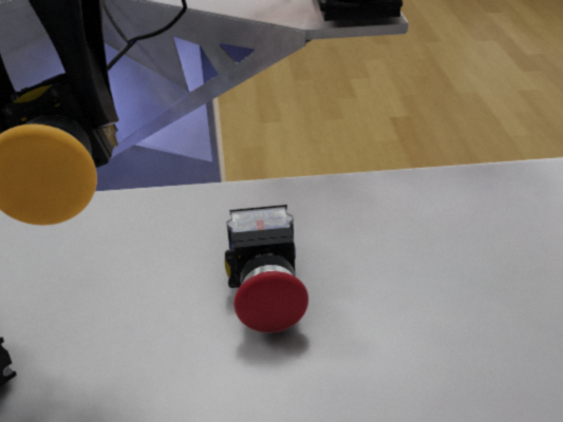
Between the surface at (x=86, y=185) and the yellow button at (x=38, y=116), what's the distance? 0.05 metres
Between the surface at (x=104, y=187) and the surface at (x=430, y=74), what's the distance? 1.44 metres
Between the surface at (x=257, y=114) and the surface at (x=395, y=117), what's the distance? 0.42 metres
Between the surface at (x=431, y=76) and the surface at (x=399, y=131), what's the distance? 0.40 metres
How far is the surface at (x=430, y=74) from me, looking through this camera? 2.26 metres
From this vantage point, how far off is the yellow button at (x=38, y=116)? 0.26 metres
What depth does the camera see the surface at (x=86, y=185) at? 0.24 metres
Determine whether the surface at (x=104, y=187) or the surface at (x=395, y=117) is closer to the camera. the surface at (x=104, y=187)
